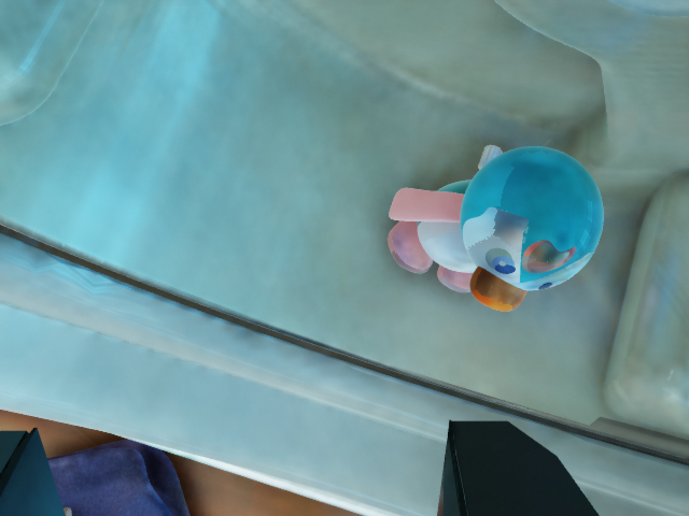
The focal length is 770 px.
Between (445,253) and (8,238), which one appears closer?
(8,238)

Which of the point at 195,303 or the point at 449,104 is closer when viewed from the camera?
the point at 195,303

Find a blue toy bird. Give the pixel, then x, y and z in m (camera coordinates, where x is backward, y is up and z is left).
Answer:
(545, 221), at (-0.164, 0.008, -0.043)

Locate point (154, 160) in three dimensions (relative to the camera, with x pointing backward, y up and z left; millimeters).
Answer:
(-193, 25, 48)

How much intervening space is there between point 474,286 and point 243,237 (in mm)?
70

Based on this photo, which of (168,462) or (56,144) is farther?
(168,462)

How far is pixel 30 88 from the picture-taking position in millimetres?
123

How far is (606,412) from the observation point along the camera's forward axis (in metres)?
0.22

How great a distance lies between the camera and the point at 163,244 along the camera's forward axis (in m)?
0.20

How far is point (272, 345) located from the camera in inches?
8.59

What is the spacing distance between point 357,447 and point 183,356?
0.205ft

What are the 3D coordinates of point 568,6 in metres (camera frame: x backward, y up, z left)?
(-0.150, 0.049, -0.044)

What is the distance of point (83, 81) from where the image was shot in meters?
0.17

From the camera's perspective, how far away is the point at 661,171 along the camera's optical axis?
8.17 inches

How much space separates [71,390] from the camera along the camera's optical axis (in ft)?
0.67

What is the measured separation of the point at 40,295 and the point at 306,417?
93 mm

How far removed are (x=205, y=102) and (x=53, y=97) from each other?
4.5 cm

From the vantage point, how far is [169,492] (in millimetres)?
306
